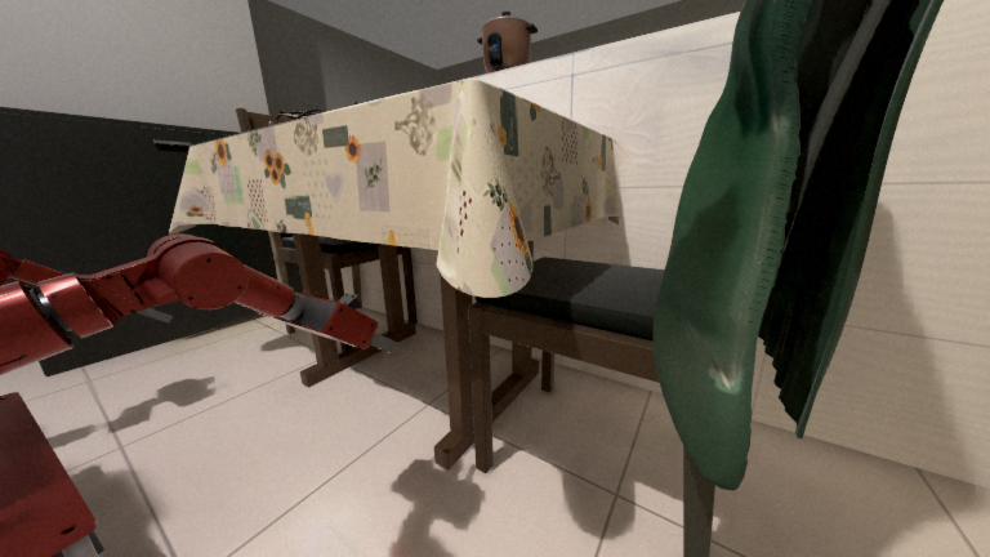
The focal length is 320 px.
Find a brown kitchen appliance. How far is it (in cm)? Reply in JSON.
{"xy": [512, 40], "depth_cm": 103.7}
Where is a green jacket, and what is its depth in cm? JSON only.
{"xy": [799, 249], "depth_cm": 50.7}
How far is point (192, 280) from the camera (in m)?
0.278
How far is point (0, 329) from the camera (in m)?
0.220
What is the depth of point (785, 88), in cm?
28.9
